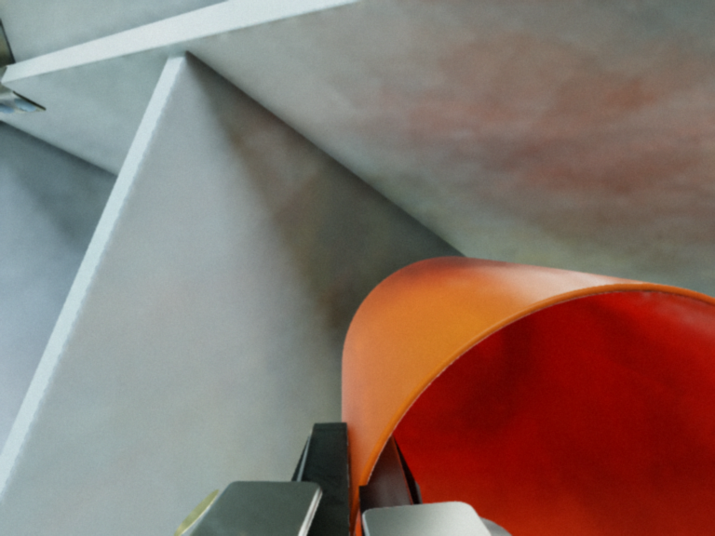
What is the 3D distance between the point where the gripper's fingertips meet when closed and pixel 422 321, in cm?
3.2

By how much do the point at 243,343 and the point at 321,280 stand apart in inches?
1.35

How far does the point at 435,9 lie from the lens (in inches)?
3.28

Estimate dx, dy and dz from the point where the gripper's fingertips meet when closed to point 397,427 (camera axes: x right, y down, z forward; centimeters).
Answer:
(1.3, 0.9, 6.2)

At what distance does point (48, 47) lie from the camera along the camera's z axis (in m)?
0.20

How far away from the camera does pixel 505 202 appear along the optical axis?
15.6 centimetres

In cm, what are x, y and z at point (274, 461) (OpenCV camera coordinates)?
(-2.7, 6.3, 17.2)

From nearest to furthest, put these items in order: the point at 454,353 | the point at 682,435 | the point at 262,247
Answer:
the point at 454,353 → the point at 682,435 → the point at 262,247

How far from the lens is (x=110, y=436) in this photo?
13.0 centimetres

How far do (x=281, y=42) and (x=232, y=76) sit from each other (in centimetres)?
3.0

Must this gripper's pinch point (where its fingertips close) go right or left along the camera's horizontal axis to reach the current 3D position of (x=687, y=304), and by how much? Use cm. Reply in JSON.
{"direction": "right", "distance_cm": 5.1}

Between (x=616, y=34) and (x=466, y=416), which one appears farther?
(x=466, y=416)

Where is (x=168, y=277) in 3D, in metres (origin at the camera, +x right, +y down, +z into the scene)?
(-0.048, 0.002, 0.135)

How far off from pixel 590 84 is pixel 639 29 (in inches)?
0.61

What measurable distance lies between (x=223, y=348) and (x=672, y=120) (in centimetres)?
12.0

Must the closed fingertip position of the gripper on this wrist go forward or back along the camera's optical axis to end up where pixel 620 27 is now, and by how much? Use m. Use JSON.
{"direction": "back", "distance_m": 0.022}

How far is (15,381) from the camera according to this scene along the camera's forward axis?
333 millimetres

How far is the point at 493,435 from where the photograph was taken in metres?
0.16

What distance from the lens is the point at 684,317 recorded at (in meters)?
0.09

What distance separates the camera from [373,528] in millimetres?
42

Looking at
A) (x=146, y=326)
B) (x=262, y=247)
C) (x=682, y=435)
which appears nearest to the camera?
(x=682, y=435)

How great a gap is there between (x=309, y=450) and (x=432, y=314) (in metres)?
0.03

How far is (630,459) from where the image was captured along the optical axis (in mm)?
120

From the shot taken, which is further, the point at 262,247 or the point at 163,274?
the point at 262,247

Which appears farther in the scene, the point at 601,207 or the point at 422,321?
the point at 601,207

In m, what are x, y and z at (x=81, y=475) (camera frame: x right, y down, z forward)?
(-0.066, 0.049, 0.126)

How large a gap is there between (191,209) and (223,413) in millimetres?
60
